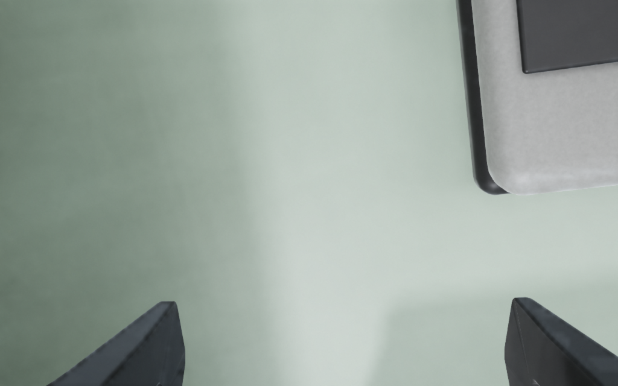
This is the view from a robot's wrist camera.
Measured from the camera, the point at 118,227 is 96.6 cm away.
The distance between the lens and the point at 381,165 is 91.2 cm.
In camera coordinates, the point at 70,132 has a depth of 95.4 cm.
